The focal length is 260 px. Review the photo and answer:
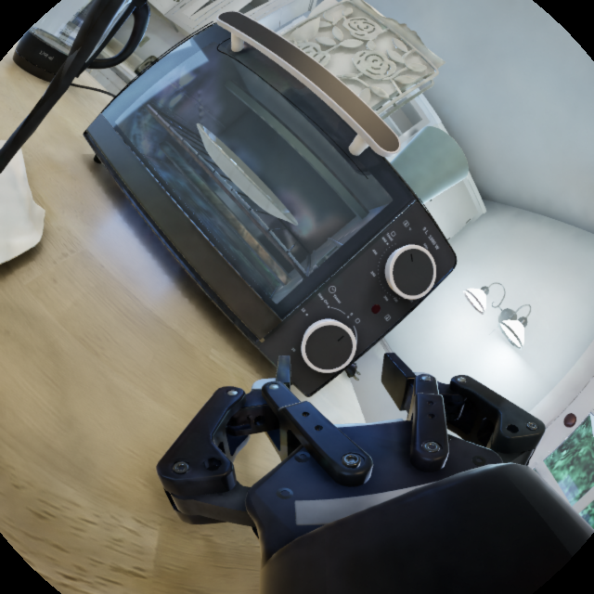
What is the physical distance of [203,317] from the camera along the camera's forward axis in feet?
0.71

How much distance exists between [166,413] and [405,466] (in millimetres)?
121

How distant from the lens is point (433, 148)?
0.26 metres

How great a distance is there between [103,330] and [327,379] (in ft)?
0.58

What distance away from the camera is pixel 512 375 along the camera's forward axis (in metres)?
0.94

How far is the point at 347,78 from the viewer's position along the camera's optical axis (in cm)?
20.3

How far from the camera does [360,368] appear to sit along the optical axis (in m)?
1.79

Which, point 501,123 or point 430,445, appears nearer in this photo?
point 430,445

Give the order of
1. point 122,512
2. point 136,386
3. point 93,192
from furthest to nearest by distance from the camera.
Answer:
point 93,192 > point 136,386 > point 122,512

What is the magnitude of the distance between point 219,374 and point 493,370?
1.42 m

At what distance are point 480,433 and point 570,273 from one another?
5.701ft

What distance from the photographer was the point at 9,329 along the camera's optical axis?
2.59 inches

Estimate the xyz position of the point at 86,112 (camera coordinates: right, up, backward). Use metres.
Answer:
(-0.335, 0.294, -0.244)

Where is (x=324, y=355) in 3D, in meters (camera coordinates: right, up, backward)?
(0.021, -0.045, -0.196)

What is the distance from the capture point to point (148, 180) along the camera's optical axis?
0.602 feet

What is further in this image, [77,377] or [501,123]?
[501,123]

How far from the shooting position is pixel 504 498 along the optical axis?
0.02m
